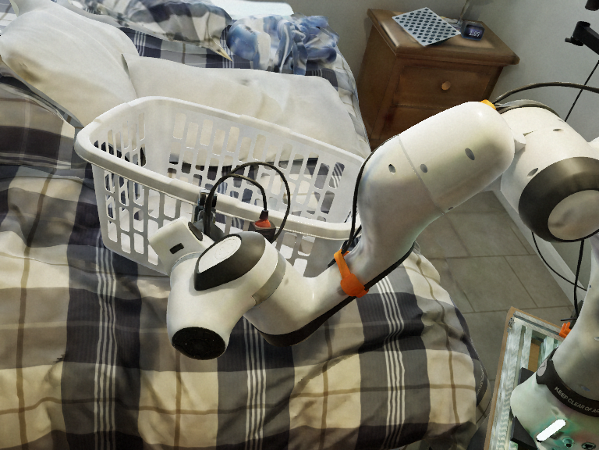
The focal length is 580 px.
For this image, determine the depth of the nightstand drawer at (408, 81). Use a full sentence.
Answer:
Looking through the camera, the nightstand drawer at (408, 81) is about 2.783m away.
Distance of the white dotted board at (423, 41) from the lens? Use a full sentence.
Answer:
From the viewpoint of this photo, the white dotted board at (423, 41) is 2.688m away.
How far do you reckon the nightstand drawer at (408, 81) is from the blue crumpled cloth at (265, 37)? Use a full sentence.
Answer:
Going straight from the nightstand drawer at (408, 81) to the blue crumpled cloth at (265, 37) covers 0.982m.
Depth reading at the blue crumpled cloth at (265, 37)? Use a full sentence.
Answer:
The z-distance from the camera to the blue crumpled cloth at (265, 37) is 2.044m.
What's the range from the camera to the white basket at (171, 191)? Use a full sentence.
Answer:
The z-distance from the camera to the white basket at (171, 191) is 1.024m.
What's the depth to point (558, 387)? Use a full sentence.
Answer:
Seen from the camera, point (558, 387) lies at a depth of 0.969m.
How far off is point (331, 30) from whoever took this picture? Use a full sentence.
Answer:
The depth at point (331, 30) is 2.402m.
distance from the white basket at (171, 191) to the white dotted board at (423, 41)? Use a full sentence.
Answer:
Measured in 3D, the distance from the white basket at (171, 191) to the white dotted board at (423, 41) is 2.013m.
